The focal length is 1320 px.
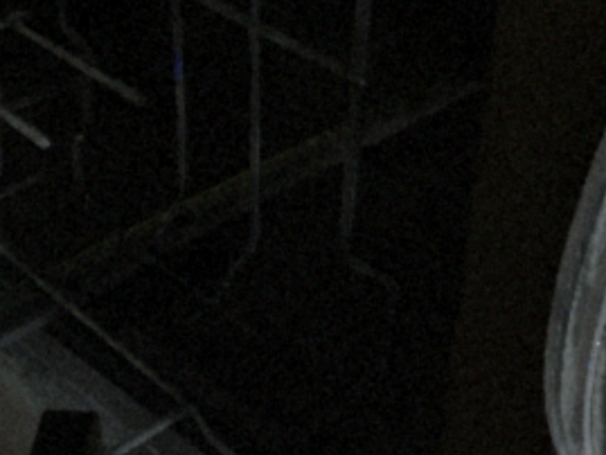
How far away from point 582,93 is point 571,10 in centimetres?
2.0

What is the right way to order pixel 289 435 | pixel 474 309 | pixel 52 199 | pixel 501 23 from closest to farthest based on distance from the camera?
pixel 501 23 → pixel 474 309 → pixel 289 435 → pixel 52 199

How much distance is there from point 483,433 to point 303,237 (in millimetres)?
330

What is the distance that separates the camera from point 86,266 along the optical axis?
62.0 cm

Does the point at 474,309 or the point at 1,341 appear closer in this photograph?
the point at 474,309

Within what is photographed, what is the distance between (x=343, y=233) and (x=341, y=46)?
0.358 metres

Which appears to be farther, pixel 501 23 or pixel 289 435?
pixel 289 435

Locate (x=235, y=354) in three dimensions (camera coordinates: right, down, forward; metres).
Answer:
(-0.032, 0.060, 0.625)

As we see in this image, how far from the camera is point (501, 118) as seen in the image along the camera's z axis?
1.072 feet

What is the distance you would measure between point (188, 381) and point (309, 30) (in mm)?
360

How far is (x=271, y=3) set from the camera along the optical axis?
0.929m

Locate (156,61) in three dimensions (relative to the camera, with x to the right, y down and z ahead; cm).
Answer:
(-9.5, -10.7, 85.5)

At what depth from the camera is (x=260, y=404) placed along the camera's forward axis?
1.960 ft

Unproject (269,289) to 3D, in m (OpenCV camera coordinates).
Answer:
(-0.017, 0.031, 0.666)

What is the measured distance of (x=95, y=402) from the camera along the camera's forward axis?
627mm

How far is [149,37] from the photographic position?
883mm

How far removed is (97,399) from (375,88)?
0.997ft

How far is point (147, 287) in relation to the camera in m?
0.634

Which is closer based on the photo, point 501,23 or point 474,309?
point 501,23

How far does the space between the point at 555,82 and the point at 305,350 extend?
33.7cm

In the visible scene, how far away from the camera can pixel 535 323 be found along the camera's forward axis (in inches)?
13.67

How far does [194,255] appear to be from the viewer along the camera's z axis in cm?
65.0

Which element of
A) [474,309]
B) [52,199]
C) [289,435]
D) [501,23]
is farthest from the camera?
[52,199]
